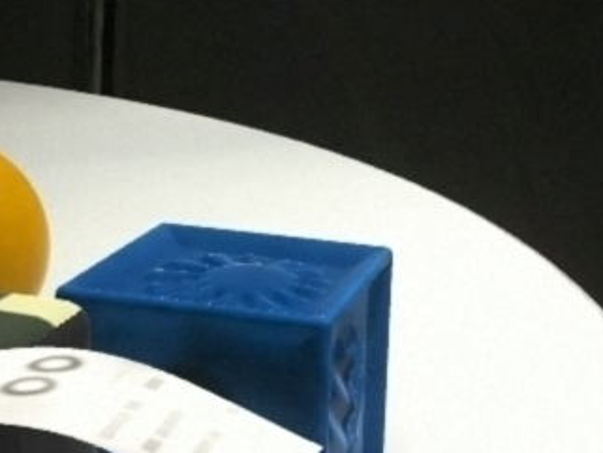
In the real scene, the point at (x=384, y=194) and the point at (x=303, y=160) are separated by 7 cm, point to point.
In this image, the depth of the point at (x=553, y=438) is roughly 33 cm.
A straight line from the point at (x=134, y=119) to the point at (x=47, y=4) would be 53 cm long.
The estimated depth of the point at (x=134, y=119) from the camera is 72 cm.
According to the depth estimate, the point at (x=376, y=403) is 30 cm from the camera.
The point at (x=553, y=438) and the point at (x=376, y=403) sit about 6 cm from each other.
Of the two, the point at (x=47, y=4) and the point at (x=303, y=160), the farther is the point at (x=47, y=4).
